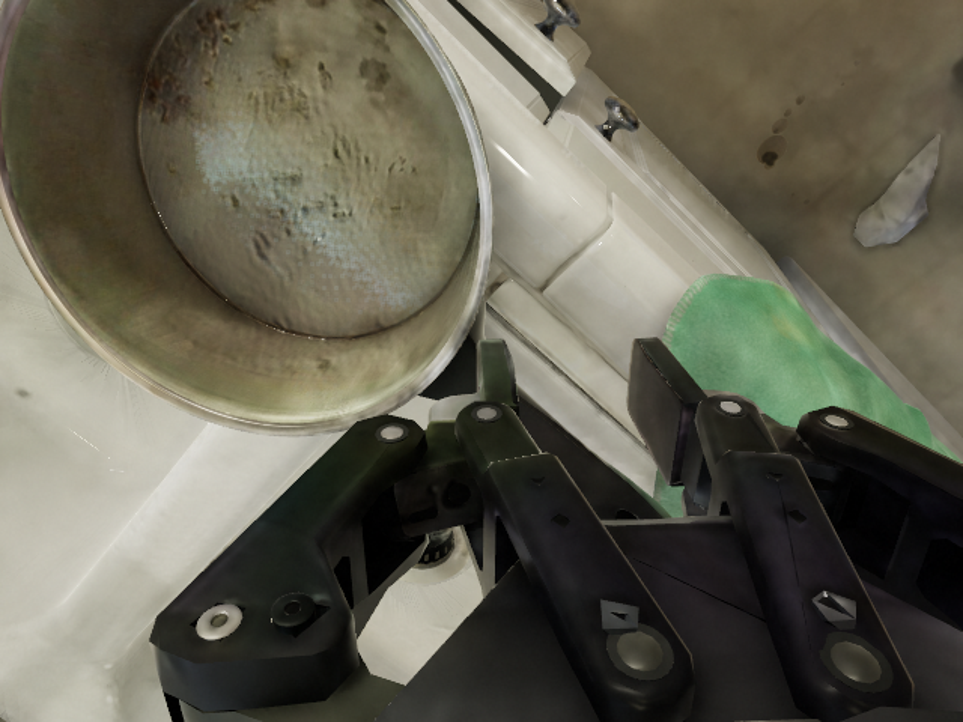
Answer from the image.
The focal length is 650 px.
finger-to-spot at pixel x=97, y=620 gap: 0.42 metres
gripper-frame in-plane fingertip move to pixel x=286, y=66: 0.09 metres to the left; 0.07 metres up
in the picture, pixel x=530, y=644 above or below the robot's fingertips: below
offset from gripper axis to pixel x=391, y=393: 0.05 metres to the left; 0.03 metres down
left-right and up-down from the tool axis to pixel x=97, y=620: 0.27 metres to the left; 0.27 metres down
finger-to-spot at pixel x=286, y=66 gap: 0.15 metres
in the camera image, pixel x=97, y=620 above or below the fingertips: below
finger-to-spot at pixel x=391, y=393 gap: 0.07 metres
